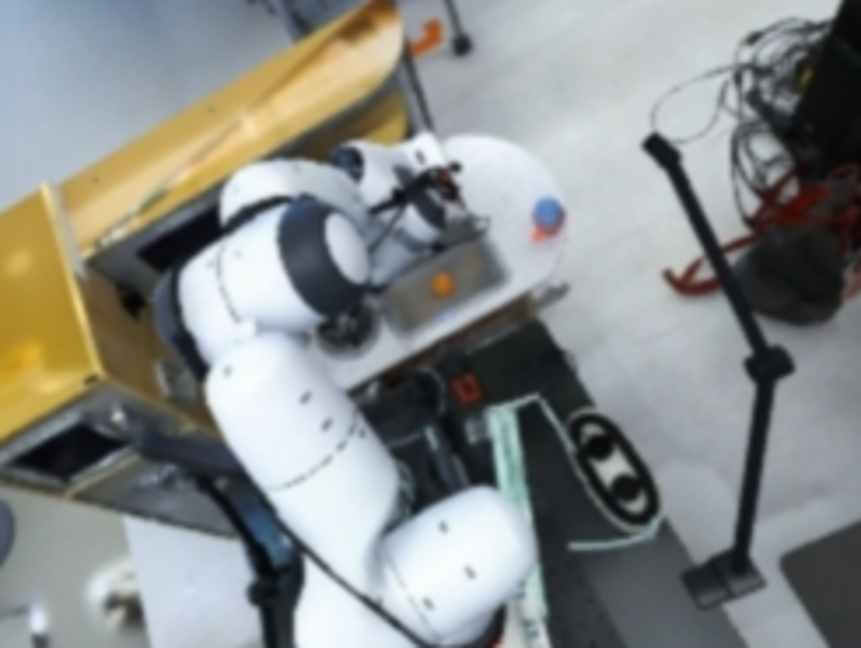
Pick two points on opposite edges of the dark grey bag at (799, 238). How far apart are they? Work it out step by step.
Actual size ≈ 36.5 cm
Edges: (763, 315), (831, 171)
Apparent size = √((831 - 763)² + (315 - 171)²) = 159 px
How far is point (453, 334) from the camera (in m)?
1.42
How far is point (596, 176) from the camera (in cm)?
207.1
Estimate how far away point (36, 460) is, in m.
1.17
